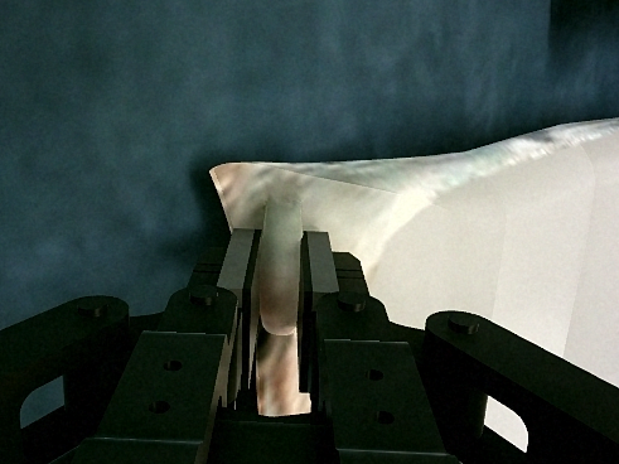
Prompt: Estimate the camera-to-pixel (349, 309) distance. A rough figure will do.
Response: 11 cm

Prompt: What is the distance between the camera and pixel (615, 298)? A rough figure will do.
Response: 26 cm

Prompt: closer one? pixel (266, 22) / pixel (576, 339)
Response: pixel (266, 22)

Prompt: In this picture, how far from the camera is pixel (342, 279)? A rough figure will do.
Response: 14 cm

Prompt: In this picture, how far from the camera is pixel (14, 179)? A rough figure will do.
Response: 13 cm

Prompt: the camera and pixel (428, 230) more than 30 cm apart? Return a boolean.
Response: false

